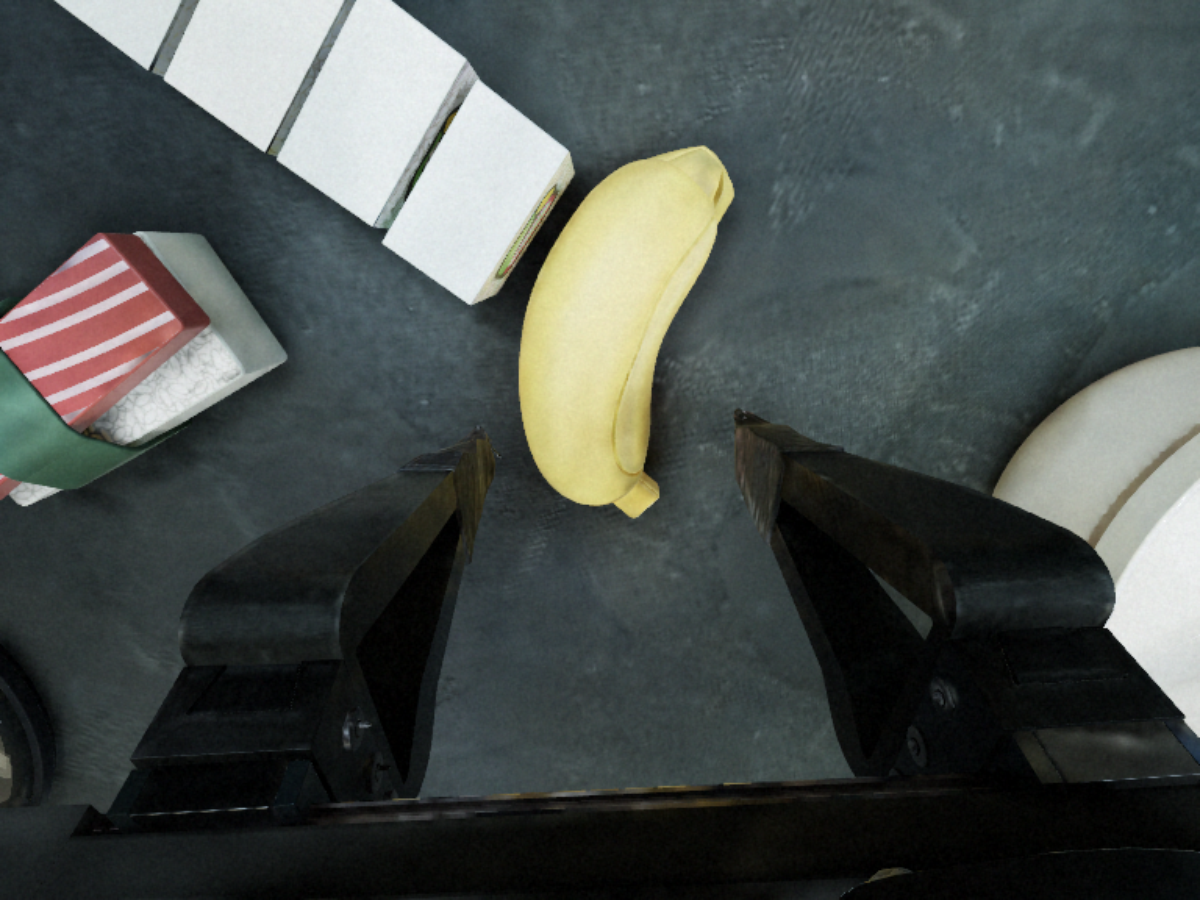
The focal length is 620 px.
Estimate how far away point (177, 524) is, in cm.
17.9
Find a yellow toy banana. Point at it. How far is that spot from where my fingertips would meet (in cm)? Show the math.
Where the fingertips would meet: at (610, 453), depth ≈ 14.3 cm
Yellow toy banana: at (613, 321), depth ≈ 12.9 cm
Ahead = object depth - fingertip depth = 12.9 - 14.3 = -1.4 cm
Right of the fingertips ≈ 0.0 cm
Down from the fingertips ≈ -2.8 cm
Straight-line distance = √(ahead² + right² + down²) = √((-1.4)² + 0.0² + (-2.8)²) = 3.1 cm
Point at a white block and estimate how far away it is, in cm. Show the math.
Position in the image: (494, 205)
Edges: (428, 276), (530, 120)
Span in pixels = √((530 - 428)² + (276 - 120)²) = 186 px
Actual span ≈ 3.5 cm
Depth = focal length × actual span / span in pixels = 620 × 3.5 / 186 = 11.7 cm
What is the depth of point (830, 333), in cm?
16.4
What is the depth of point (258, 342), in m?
0.15
